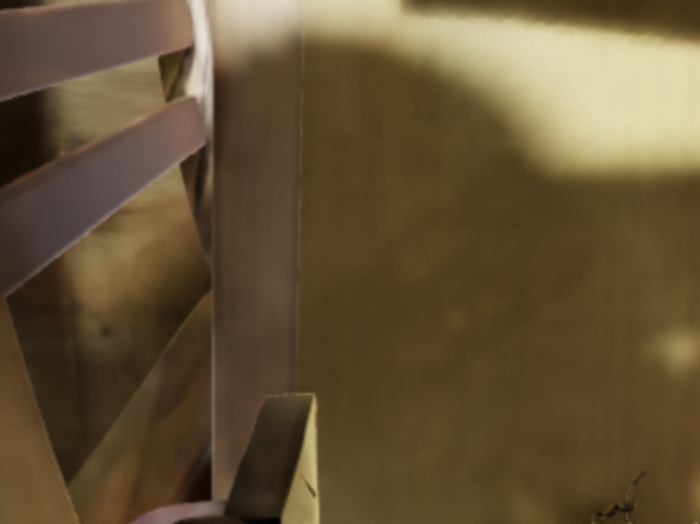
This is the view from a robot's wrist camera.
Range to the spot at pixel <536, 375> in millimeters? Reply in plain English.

Estimated at 332 millimeters.

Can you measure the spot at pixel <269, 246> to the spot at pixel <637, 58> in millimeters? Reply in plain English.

approx 117 millimeters

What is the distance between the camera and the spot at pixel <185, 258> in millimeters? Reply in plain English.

I'd say 1121 millimeters.

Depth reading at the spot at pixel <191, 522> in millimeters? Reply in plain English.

116 millimeters, roughly.

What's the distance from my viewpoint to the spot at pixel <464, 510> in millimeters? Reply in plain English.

Its depth is about 344 millimeters.

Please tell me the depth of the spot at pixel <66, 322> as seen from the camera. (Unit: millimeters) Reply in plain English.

Around 1135 millimeters.

